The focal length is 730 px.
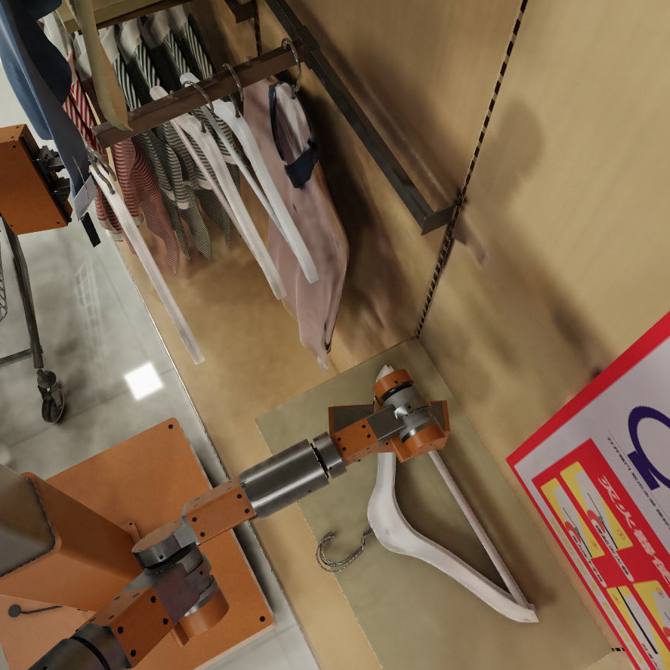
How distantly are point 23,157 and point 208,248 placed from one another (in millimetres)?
950

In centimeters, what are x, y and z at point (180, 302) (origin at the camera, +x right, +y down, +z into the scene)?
(-45.2, -9.5, 214.3)

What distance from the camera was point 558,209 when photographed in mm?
714

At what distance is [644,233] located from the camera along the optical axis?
0.613 meters

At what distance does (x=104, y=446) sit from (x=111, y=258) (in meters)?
0.610

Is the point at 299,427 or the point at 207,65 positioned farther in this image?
the point at 207,65

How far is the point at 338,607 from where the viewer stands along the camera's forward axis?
5.960 feet

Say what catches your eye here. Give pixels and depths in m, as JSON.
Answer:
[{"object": "clothes rack", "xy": [308, 50], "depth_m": 0.999}, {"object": "white hanger", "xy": [295, 243], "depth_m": 1.114}, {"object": "hanging blue shirt", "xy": [37, 87], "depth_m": 0.627}, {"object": "metal shopping cart", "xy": [56, 403], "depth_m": 2.047}]

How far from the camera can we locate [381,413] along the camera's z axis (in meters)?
0.810

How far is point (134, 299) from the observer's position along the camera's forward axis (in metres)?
2.262

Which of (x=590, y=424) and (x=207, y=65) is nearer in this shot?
(x=590, y=424)

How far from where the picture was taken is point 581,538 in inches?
39.98

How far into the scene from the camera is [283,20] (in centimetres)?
104.0

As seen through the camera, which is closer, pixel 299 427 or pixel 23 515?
pixel 23 515

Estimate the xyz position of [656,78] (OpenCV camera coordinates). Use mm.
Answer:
(231, -185, 527)

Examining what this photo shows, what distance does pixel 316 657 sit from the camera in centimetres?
177.0

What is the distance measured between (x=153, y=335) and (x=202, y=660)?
97.0 cm

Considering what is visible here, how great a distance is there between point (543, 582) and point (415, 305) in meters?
0.485
